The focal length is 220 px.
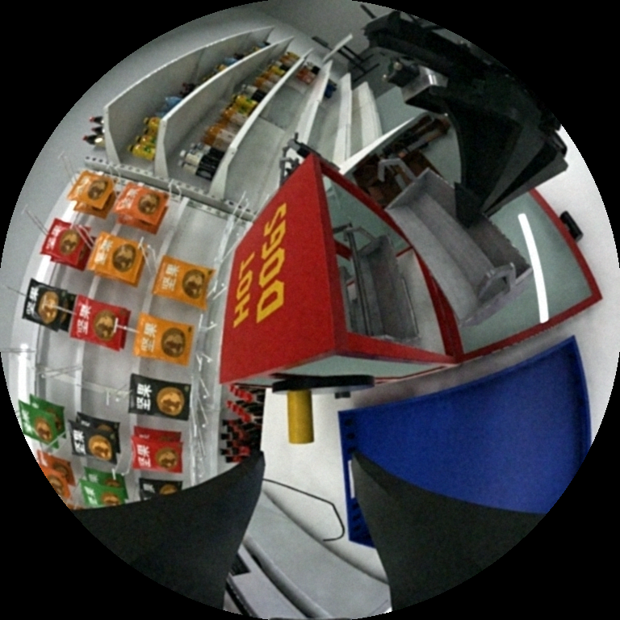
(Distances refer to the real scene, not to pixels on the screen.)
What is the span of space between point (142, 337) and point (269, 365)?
67.2 centimetres

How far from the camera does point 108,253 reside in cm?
46.9

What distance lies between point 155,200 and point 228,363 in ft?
2.592

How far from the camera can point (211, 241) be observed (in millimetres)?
908

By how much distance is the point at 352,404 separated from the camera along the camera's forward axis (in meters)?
0.288

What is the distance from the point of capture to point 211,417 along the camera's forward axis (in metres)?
0.788

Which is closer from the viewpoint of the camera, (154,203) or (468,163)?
(468,163)

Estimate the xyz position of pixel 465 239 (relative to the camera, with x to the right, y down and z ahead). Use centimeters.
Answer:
(10.1, -4.6, 11.0)

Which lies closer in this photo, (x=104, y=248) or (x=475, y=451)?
(x=475, y=451)

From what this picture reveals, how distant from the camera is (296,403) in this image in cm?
12.1

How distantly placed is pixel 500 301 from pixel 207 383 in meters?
0.963

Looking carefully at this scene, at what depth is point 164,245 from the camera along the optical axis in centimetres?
72.4

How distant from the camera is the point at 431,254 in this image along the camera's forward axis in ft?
0.405

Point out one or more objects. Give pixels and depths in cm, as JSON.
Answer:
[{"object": "long grey tray", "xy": [427, 207], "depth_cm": 13.6}]

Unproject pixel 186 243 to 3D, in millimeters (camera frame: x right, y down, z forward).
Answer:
(-558, -300, 828)

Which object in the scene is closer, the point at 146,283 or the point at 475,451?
the point at 475,451

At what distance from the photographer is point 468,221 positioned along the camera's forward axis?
0.327ft

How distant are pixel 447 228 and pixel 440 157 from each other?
0.814ft
